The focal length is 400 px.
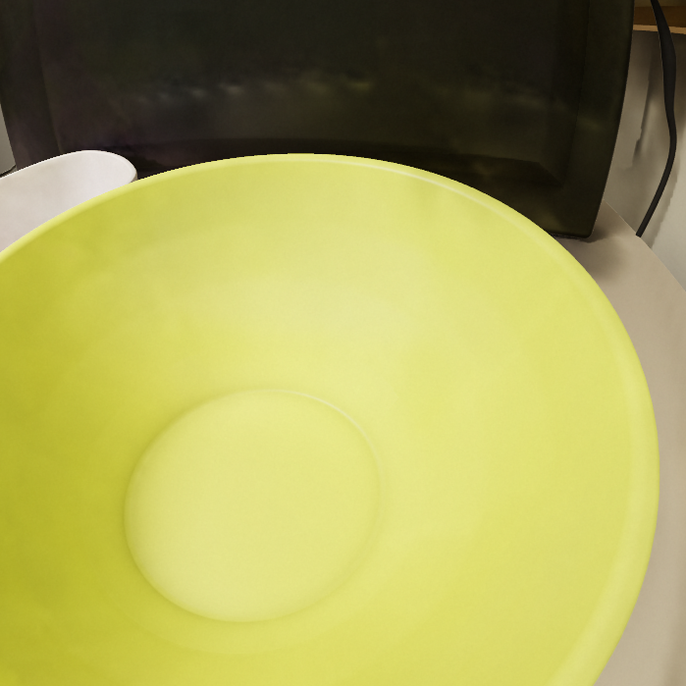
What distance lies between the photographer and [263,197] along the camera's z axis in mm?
133

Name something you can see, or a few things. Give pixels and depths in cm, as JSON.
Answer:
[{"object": "yellow bowl", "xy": [251, 395], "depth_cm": 14.7}]

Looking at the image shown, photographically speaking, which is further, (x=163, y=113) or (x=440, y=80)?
(x=163, y=113)

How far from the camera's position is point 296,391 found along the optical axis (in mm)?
148

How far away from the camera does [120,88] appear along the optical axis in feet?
0.653

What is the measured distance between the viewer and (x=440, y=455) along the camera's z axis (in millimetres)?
109

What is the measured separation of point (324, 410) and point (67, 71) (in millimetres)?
295

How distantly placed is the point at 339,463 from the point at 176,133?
0.230 metres

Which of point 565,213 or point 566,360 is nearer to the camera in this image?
point 566,360

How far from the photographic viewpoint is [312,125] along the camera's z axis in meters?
0.211

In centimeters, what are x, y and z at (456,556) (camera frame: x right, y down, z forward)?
(2.6, 4.9, 8.0)

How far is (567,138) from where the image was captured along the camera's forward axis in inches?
7.95

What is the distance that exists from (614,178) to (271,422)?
17.03 inches

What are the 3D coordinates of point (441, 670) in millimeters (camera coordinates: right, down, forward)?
(17, 56, 50)

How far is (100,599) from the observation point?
76 millimetres

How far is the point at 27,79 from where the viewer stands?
202 mm

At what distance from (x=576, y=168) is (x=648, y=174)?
0.497ft

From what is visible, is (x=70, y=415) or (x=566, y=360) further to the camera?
(x=70, y=415)
